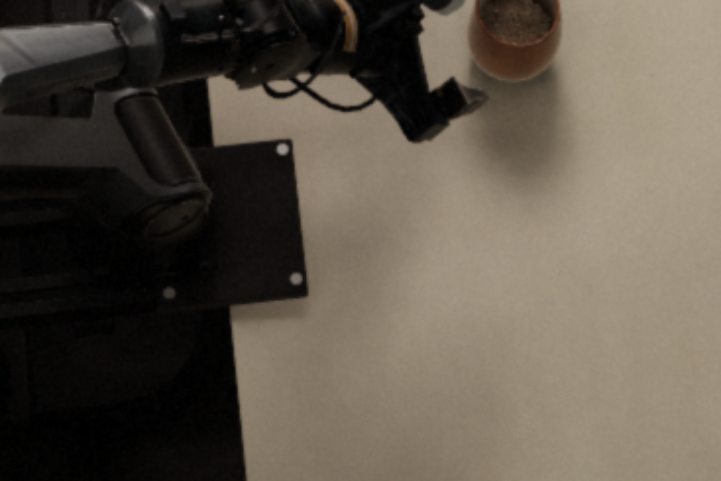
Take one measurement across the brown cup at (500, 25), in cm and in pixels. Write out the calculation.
True span ≈ 7.3 cm
Opposite edges: (467, 25), (561, 25)
Apparent span = 561 - 467 = 94 px
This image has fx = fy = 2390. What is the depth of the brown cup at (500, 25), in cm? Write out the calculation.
Depth = focal length * true span / apparent span = 2390 * 7.3 / 94 = 185.6 cm
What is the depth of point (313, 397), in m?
1.768
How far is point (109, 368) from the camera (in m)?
2.335
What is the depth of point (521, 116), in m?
1.871
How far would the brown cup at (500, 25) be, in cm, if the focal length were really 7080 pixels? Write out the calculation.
Depth = focal length * true span / apparent span = 7080 * 7.3 / 94 = 549.8 cm
